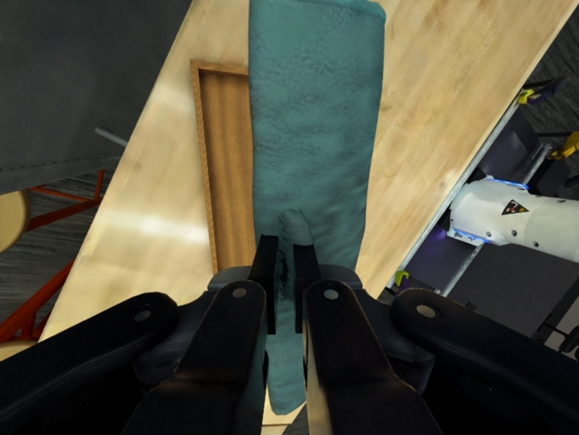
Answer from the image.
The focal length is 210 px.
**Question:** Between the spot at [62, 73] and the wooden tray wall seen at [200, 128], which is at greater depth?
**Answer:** the spot at [62, 73]

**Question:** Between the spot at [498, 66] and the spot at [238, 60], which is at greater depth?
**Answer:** the spot at [498, 66]

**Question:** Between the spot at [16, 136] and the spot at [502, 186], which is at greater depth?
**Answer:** the spot at [502, 186]

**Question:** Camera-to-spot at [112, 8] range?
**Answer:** 35.6cm

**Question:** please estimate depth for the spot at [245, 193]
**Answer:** 32.7cm

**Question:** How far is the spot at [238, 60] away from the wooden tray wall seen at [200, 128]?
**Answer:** 10.6cm

